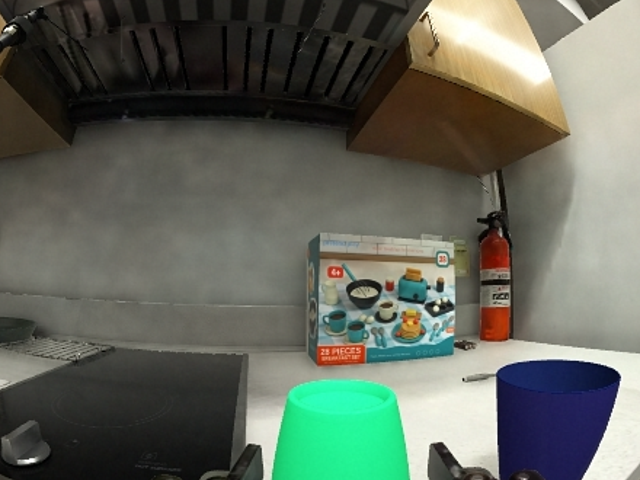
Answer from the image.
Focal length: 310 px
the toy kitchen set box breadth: 30.0 cm.
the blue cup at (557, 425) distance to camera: 10.5 cm.
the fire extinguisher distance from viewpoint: 74.1 cm.
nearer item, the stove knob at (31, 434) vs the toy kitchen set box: The stove knob.
